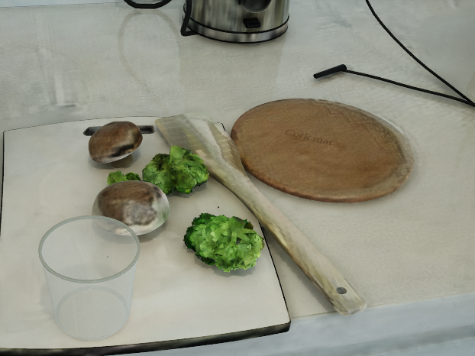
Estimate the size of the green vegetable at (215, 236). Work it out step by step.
Physical span ≈ 6.2 cm
Edge pixels: (190, 226), (259, 255)
Span in pixels = √((259 - 190)² + (255 - 226)²) = 75 px
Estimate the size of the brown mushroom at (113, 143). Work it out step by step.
Physical span ≈ 4.5 cm
Edge pixels: (104, 163), (125, 120)
Span in pixels = √((125 - 104)² + (163 - 120)²) = 48 px
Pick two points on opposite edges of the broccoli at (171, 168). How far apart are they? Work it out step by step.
Physical span ≈ 5.3 cm
Edge pixels: (153, 157), (200, 186)
Span in pixels = √((200 - 153)² + (186 - 157)²) = 55 px
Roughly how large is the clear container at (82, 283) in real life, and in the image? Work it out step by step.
Physical span ≈ 8.6 cm
Edge pixels: (80, 216), (111, 334)
Span in pixels = √((111 - 80)² + (334 - 216)²) = 122 px
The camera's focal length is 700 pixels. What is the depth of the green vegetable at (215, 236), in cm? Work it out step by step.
Distance = focal length × physical span / span in pixels = 700 × 6.2 / 75 = 57.9 cm
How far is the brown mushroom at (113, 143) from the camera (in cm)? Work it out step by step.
Distance = focal length × physical span / span in pixels = 700 × 4.5 / 48 = 65.6 cm
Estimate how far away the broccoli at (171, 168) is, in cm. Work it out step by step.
Distance = focal length × physical span / span in pixels = 700 × 5.3 / 55 = 67.5 cm
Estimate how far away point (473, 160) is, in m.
0.717
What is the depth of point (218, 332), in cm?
50.1
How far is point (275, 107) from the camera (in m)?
0.766
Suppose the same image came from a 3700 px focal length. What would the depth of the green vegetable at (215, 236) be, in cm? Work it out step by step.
Distance = focal length × physical span / span in pixels = 3700 × 6.2 / 75 = 305.9 cm
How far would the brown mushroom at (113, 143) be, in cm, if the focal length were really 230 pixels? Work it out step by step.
Distance = focal length × physical span / span in pixels = 230 × 4.5 / 48 = 21.6 cm
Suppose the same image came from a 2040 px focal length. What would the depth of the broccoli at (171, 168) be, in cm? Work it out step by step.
Distance = focal length × physical span / span in pixels = 2040 × 5.3 / 55 = 196.6 cm
